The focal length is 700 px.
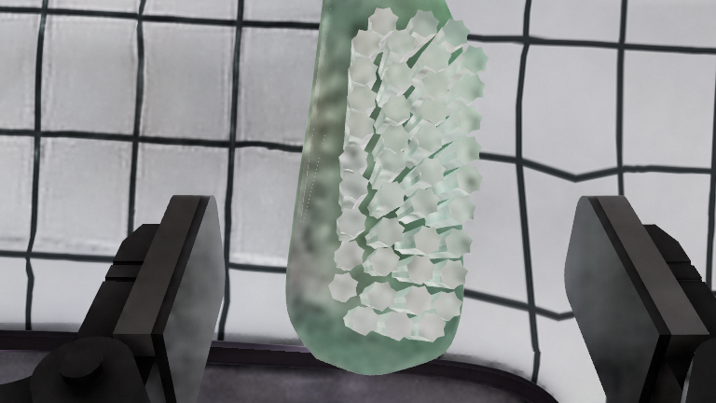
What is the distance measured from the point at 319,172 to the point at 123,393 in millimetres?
65

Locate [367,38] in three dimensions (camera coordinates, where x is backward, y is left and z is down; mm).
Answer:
(-126, -2, -29)

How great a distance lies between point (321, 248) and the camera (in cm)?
13.7

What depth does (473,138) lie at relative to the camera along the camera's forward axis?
0.126 metres

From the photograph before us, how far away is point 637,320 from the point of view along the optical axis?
0.326ft

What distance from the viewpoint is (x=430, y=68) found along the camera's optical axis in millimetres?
125

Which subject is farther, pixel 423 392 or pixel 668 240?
pixel 423 392

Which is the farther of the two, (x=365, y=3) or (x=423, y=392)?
(x=423, y=392)

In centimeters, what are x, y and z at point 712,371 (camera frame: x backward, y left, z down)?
(-8.5, -4.3, 2.1)

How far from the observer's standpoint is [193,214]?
11.6 cm

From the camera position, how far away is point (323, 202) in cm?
13.7

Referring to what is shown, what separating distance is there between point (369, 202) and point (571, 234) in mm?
38

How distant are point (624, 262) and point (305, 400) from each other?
0.186 meters

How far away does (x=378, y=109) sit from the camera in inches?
5.41

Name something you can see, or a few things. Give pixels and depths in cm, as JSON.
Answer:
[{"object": "green brush", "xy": [375, 132], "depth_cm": 13.7}]

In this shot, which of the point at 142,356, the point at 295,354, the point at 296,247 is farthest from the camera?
the point at 295,354

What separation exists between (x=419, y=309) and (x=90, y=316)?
55mm

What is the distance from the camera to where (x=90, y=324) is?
0.100m
